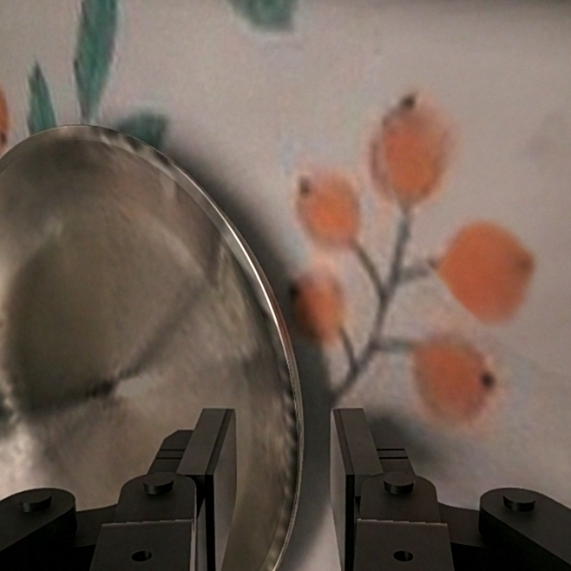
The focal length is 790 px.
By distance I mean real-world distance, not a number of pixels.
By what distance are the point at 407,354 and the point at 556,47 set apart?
6.9 centimetres

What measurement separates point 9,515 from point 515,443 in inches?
3.79

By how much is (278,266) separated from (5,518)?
9.0 cm

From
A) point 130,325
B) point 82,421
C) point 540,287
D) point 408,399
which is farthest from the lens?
point 82,421

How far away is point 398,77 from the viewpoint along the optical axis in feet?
0.529

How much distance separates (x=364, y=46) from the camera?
0.542 ft

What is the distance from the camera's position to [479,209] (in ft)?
0.508

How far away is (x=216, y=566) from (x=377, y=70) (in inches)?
4.05

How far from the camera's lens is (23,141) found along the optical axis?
8.63 inches

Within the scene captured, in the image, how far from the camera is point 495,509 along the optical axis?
0.119 m

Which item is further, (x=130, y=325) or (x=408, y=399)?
(x=130, y=325)

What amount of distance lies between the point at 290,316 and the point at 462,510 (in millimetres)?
72

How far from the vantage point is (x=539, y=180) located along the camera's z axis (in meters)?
0.147

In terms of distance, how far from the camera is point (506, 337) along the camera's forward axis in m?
0.156

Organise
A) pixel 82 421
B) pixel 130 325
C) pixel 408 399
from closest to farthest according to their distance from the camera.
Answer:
pixel 408 399
pixel 130 325
pixel 82 421

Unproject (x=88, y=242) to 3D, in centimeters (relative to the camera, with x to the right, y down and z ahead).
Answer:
(-5.6, -1.2, 22.5)

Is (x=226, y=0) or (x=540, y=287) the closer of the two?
(x=540, y=287)

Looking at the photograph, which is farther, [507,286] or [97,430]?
[97,430]

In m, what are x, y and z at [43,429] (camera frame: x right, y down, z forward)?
(-0.078, 0.046, 0.253)

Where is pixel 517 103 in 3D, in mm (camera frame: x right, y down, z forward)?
(44, -34, 147)

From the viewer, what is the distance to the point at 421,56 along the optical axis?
0.158 meters

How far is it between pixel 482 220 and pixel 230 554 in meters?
0.109

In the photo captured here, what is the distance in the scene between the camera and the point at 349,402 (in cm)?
18.2
